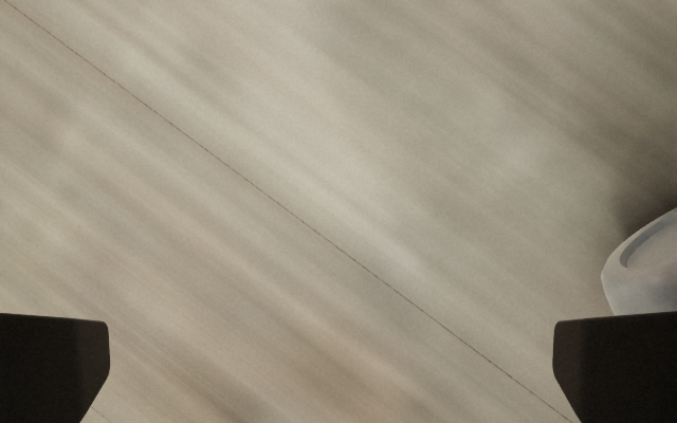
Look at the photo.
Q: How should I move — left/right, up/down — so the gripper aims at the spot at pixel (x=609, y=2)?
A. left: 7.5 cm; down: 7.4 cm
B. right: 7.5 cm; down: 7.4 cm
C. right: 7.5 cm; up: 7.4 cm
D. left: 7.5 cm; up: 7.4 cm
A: C.
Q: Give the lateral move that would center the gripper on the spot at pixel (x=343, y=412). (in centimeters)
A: right: 0.3 cm
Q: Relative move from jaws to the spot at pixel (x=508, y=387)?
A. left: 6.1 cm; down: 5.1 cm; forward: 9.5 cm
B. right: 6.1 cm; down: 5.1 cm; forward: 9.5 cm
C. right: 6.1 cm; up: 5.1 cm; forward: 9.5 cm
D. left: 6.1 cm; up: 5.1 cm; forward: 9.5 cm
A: B.
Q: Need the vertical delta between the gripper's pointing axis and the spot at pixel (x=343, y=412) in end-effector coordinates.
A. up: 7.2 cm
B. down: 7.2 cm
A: B.
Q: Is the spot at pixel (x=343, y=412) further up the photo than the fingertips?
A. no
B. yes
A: A.
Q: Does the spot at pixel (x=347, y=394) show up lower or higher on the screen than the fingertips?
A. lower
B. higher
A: A.
